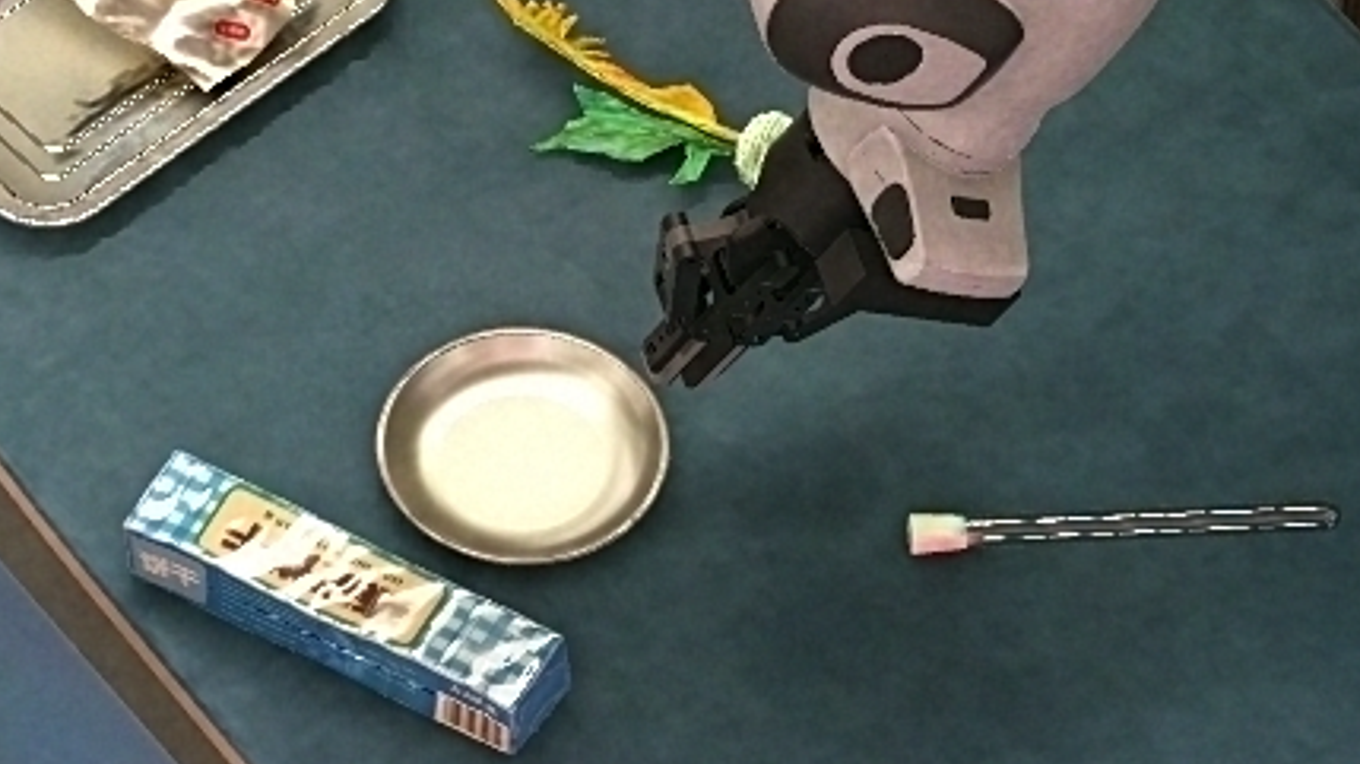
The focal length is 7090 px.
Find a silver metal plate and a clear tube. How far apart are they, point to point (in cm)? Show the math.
Silver metal plate: pixel (489, 458), depth ~ 330.2 cm
Clear tube: pixel (993, 524), depth ~ 325.9 cm
Difference across the image ~ 23.3 cm
Depth difference = 330.2 - 325.9 = 4.3 cm
Total distance = sqrt(difference across the image**2 + depth difference**2) = sqrt(23.3**2 + 4.3**2) = 23.7 cm
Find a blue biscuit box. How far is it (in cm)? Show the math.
Position in the image: (502, 676)
Edge pixels: (139, 503), (554, 704)
Apparent size = sqrt((554 - 139)**2 + (704 - 503)**2) = 461 px
Physical size ~ 21.1 cm
Distance from the camera = focal length * physical size / apparent size = 7090 * 21.1 / 461 = 324.5 cm
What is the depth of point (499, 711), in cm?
317.7
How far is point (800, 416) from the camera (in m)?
3.316
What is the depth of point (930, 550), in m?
3.262
